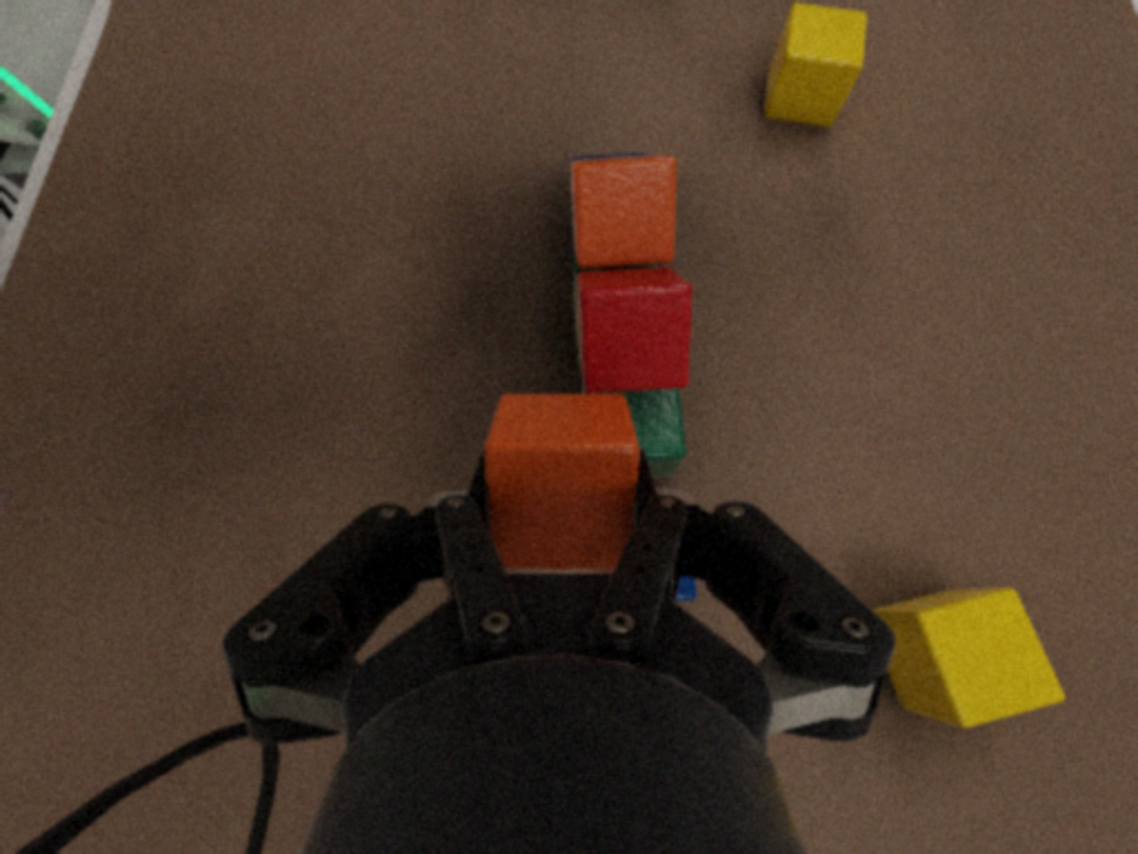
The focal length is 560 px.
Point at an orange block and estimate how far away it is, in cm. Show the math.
Position in the image: (605, 230)
Opposite edges: (573, 213), (675, 208)
Size in the image = sqrt((675 - 573)^2 + (213 - 208)^2) = 102 px
Real size: about 5.0 cm
Depth = focal length * real size / size in the image = 560 * 5.0 / 102 = 27.5 cm
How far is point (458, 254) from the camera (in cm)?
37.2
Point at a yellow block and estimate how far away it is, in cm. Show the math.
Position in the image: (992, 679)
Opposite edges: (950, 589), (986, 722)
Size in the image = sqrt((986 - 950)^2 + (722 - 589)^2) = 138 px
Real size: about 6.1 cm
Depth = focal length * real size / size in the image = 560 * 6.1 / 138 = 24.8 cm
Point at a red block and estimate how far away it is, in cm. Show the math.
Position in the image: (619, 343)
Opposite edges: (632, 269), (639, 391)
Size in the image = sqrt((639 - 632)^2 + (391 - 269)^2) = 122 px
Real size: about 5.9 cm
Depth = focal length * real size / size in the image = 560 * 5.9 / 122 = 27.1 cm
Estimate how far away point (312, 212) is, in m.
0.385
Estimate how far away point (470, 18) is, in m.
0.437
